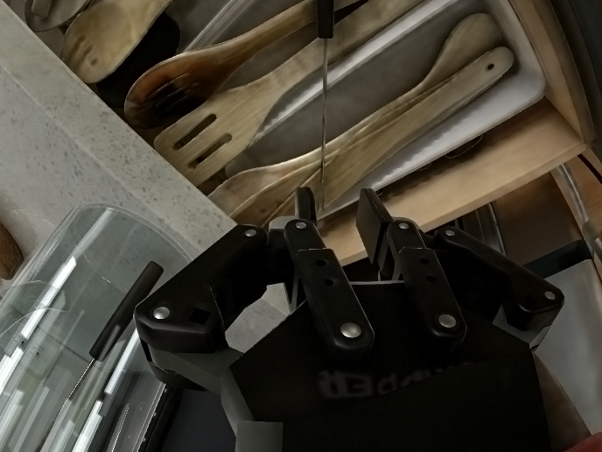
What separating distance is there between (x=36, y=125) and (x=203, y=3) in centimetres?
16.9

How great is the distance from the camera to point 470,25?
208mm

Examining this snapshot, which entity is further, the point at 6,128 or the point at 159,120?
the point at 159,120

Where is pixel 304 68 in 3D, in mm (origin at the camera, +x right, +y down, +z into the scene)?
(4, -118, 241)

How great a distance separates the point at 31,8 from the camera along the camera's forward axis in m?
0.188

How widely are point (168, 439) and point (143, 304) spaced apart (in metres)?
0.384

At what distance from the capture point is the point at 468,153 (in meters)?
0.261

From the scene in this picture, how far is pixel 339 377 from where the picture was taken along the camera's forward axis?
7.2 centimetres

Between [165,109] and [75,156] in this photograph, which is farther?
[165,109]

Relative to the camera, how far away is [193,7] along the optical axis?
23.7 centimetres

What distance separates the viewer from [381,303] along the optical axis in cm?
9.6

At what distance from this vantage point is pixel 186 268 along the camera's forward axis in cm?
10.0

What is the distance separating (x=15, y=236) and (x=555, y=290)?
1.374 ft

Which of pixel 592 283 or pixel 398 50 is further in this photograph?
pixel 398 50

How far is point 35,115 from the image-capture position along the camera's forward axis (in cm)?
15.0

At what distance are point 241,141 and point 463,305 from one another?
0.717 feet

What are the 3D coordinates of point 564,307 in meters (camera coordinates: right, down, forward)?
(0.189, 0.064, 0.193)
